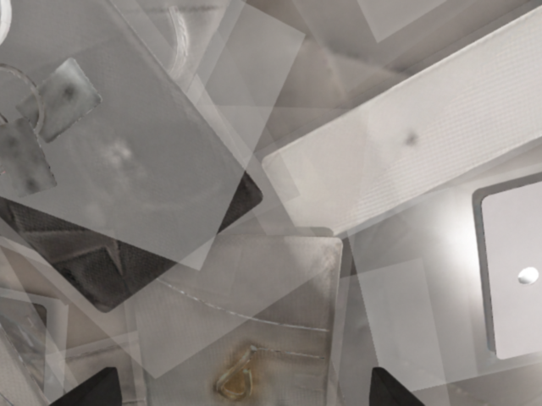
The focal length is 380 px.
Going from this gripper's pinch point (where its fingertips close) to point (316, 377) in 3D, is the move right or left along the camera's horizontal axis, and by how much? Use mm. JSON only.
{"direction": "right", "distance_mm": 22}

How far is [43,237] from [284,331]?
0.069 m

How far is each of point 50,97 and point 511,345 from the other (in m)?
0.143

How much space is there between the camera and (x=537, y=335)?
0.373ft

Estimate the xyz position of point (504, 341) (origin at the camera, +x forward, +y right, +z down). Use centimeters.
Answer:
(11.4, 7.2, 4.2)

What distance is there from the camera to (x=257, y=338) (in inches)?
4.33

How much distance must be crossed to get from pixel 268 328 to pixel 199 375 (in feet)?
0.089

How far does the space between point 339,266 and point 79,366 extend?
0.086 metres

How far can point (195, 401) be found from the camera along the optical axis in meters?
0.118

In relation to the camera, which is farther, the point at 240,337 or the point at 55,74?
the point at 240,337

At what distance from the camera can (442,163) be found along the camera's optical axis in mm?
96

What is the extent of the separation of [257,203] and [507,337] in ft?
0.291

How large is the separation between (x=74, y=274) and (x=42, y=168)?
30 mm

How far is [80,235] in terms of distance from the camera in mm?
95

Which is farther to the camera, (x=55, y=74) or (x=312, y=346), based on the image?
(x=312, y=346)

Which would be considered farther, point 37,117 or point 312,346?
point 312,346

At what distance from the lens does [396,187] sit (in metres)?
0.098

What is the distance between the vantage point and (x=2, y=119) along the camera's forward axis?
82 millimetres

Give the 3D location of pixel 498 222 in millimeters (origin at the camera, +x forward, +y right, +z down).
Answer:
(101, 62, 5)

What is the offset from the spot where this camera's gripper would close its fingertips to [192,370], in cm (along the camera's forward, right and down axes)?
(0.3, -1.6, -0.3)

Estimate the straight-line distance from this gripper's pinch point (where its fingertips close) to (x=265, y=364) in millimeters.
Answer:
8

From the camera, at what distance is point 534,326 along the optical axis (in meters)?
0.113

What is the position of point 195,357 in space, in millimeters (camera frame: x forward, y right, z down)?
(112, -23, 46)

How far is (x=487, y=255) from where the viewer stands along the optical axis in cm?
10.4
